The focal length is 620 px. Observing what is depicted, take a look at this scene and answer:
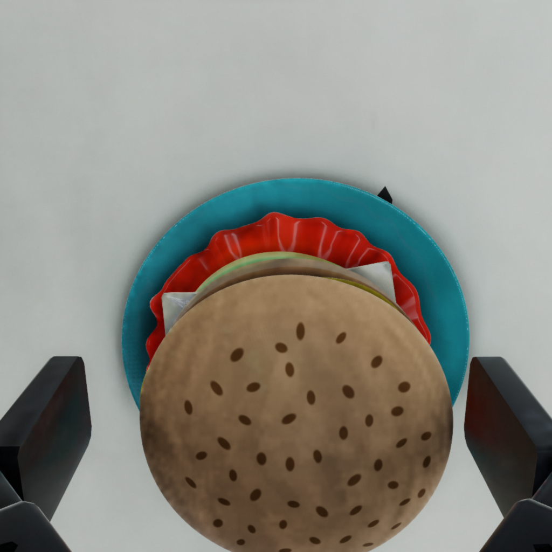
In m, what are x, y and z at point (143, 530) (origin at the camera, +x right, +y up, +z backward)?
(-0.044, -0.085, -0.207)

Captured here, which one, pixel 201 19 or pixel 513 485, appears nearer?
pixel 513 485

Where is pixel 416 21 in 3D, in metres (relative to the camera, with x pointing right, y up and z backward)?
(0.036, 0.065, -0.158)

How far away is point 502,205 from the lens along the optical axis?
17.3 centimetres

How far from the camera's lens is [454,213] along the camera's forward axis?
17.3 centimetres

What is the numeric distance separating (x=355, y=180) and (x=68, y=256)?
84 millimetres

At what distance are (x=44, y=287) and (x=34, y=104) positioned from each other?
0.169 feet

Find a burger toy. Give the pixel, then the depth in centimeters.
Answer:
[235,430], 11.8 centimeters

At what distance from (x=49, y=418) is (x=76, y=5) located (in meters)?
0.104

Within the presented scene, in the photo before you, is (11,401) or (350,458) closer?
(350,458)

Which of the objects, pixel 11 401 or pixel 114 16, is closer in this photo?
pixel 114 16

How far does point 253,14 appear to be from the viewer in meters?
0.158

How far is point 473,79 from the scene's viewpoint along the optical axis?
0.162 metres

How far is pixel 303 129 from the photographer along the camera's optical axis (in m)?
0.167

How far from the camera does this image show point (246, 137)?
0.550ft

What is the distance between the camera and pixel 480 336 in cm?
18.5

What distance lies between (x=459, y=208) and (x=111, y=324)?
0.106 m

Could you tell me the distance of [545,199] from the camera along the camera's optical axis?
172mm
